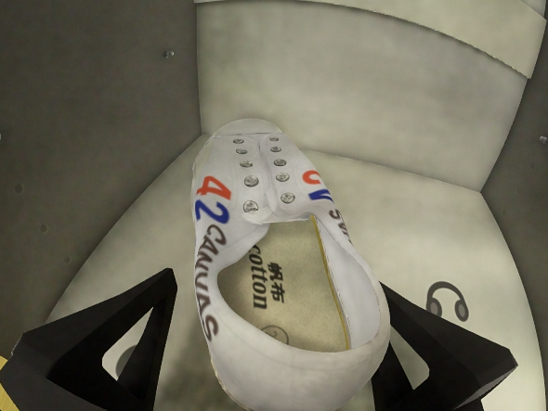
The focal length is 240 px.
Of the white canvas shoe near x=277, y=297 and the surface at x=241, y=95, the shallower in depth is the white canvas shoe near x=277, y=297.
From where the picture was taken, the surface at x=133, y=247 is about 154 millimetres away.
The distance from the camera to the surface at x=421, y=115 is 205 millimetres.
The surface at x=459, y=207 is at a depth of 206 millimetres.
The surface at x=159, y=265 lies at roughly 145 millimetres from the camera.
